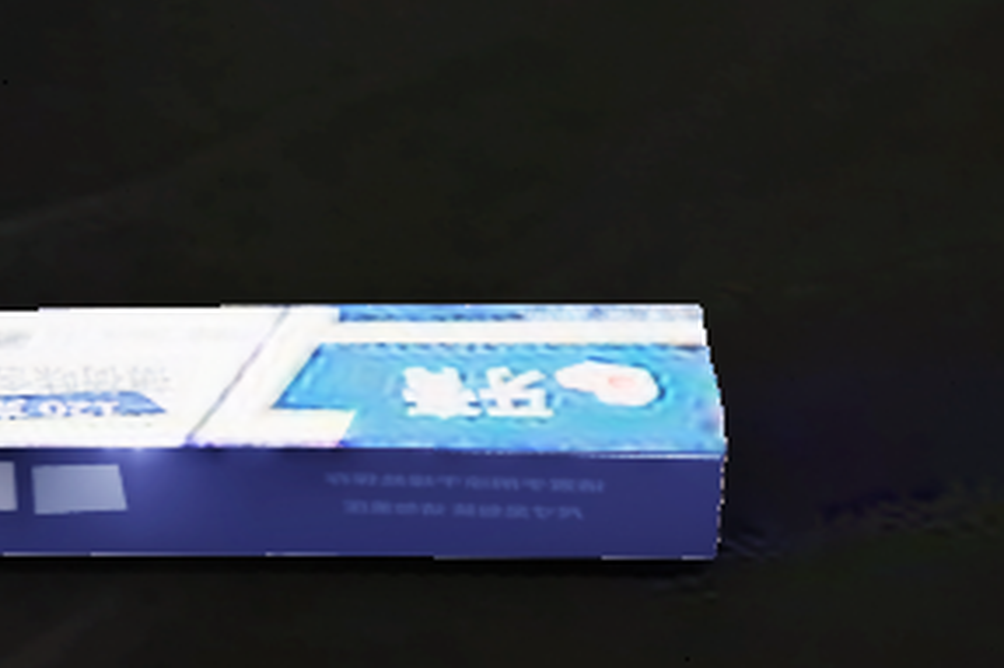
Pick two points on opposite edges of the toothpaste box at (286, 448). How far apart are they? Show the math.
Real span: about 6.8 cm
Edges: (286, 307), (286, 556)
Apparent span = 556 - 307 = 249 px
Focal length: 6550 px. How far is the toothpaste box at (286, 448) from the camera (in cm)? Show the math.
Depth = focal length * real span / apparent span = 6550 * 6.8 / 249 = 178.9 cm
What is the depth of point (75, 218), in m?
1.858
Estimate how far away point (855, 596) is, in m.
1.737
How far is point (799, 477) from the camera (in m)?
1.774
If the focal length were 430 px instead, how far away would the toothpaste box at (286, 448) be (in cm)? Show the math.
Depth = focal length * real span / apparent span = 430 * 6.8 / 249 = 11.7 cm
